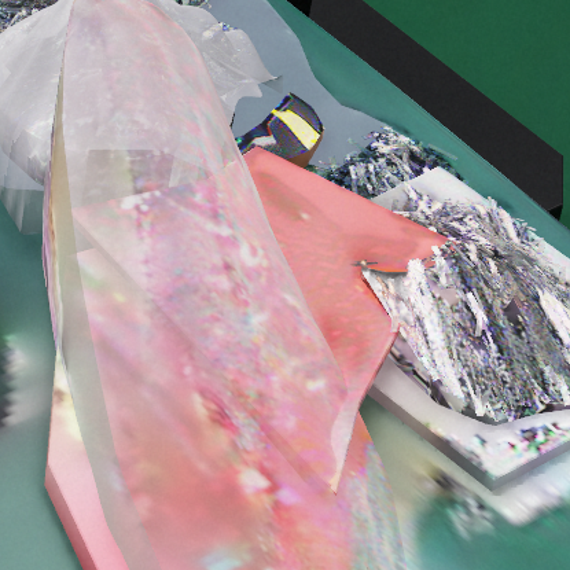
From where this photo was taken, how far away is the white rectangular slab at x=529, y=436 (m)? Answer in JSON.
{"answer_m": 3.2}
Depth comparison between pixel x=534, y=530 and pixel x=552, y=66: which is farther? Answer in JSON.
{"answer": "pixel x=552, y=66"}
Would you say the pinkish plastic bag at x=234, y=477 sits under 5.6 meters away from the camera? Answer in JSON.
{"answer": true}
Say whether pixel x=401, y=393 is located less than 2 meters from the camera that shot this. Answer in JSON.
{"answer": false}
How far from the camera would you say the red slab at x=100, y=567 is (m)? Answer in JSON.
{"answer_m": 3.0}
